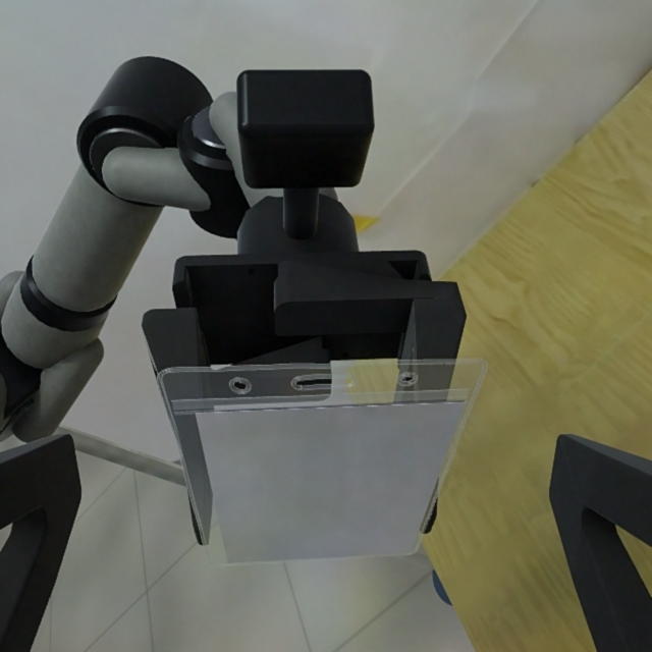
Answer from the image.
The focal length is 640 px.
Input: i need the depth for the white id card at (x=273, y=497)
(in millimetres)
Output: 193 mm
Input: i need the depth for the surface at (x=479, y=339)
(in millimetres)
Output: 710 mm
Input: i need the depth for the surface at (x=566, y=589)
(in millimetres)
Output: 534 mm
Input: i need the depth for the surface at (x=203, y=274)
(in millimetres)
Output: 254 mm
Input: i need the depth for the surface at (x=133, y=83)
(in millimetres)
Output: 333 mm
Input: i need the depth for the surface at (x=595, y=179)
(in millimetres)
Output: 694 mm
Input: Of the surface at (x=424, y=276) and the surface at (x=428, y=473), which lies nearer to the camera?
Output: The surface at (x=428, y=473)
